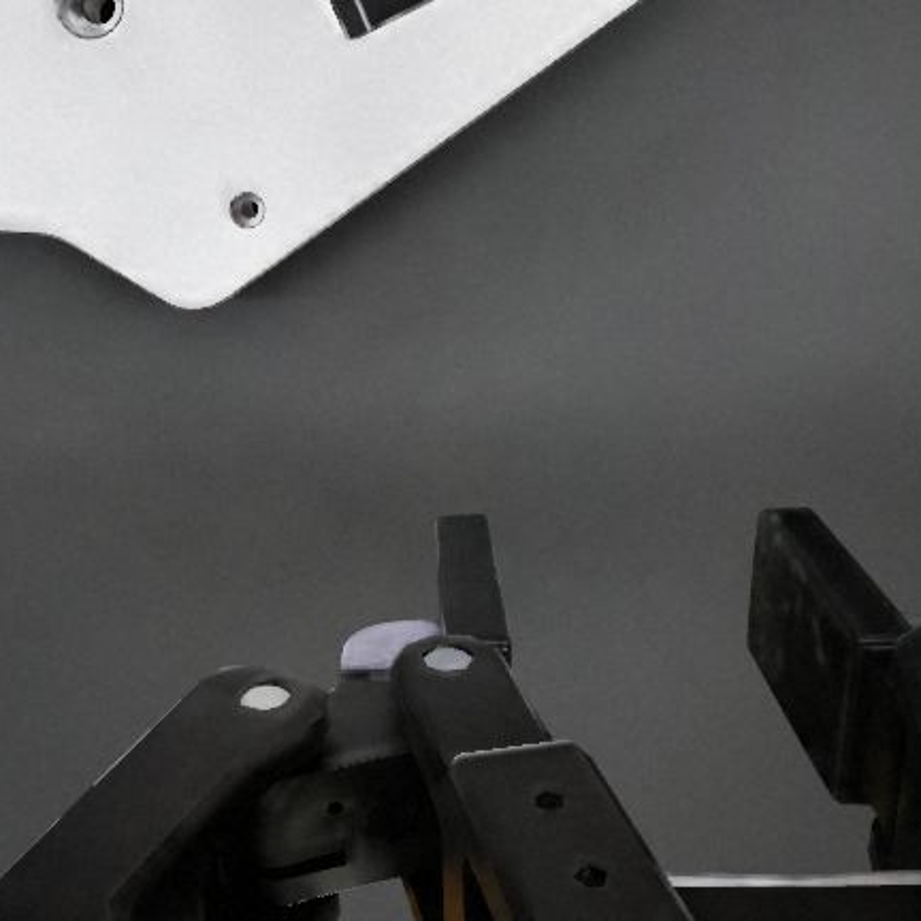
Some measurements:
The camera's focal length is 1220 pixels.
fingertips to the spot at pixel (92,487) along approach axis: 9 centimetres.
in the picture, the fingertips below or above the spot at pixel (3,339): Below.
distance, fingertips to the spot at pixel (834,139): 12 centimetres.
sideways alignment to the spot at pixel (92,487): Left: 10 centimetres.
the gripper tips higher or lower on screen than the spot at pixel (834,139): Lower.
